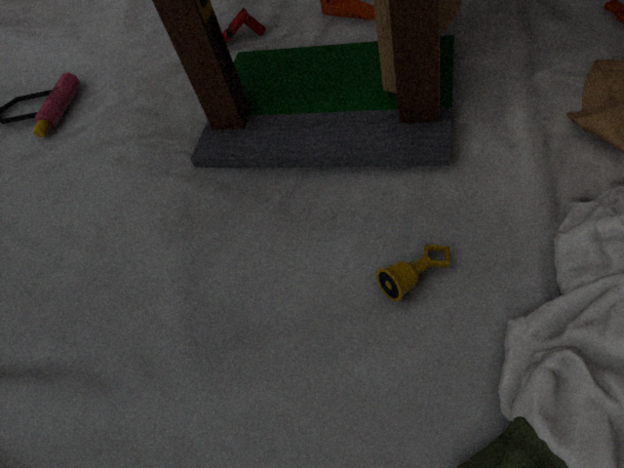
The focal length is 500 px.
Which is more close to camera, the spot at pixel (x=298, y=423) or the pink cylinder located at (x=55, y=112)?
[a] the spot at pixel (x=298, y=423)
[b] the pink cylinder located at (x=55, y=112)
a

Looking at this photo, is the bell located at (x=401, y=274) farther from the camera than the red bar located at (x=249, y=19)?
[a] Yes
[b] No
b

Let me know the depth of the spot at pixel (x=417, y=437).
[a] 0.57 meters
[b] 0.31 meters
b

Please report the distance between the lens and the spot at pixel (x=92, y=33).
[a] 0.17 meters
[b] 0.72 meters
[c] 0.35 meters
b

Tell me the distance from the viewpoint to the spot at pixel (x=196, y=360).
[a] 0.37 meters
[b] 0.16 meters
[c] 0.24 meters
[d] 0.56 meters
a

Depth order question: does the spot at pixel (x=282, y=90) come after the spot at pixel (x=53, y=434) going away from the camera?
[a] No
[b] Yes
b

